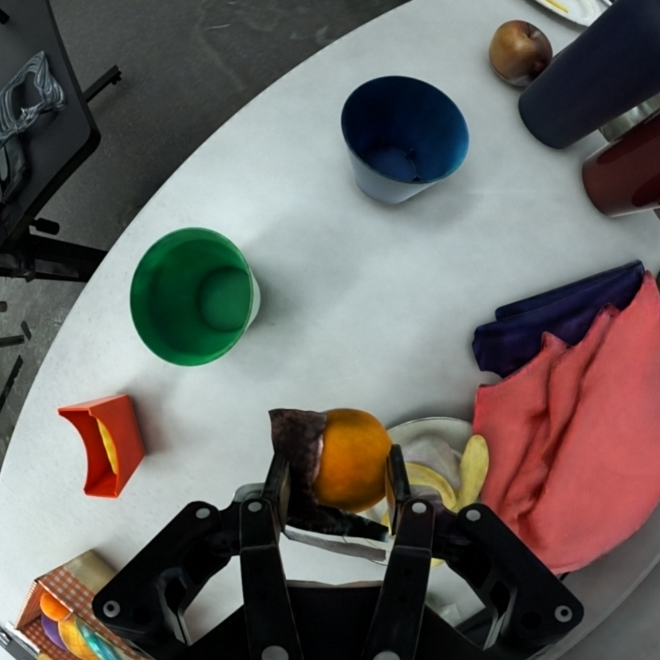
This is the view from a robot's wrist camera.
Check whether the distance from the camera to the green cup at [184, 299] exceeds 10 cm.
yes
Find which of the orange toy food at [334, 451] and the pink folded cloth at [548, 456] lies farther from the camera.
the pink folded cloth
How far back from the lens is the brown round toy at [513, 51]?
19.5 cm
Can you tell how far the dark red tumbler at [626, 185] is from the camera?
19.1 cm
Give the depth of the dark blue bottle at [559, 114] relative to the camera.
19.7 cm
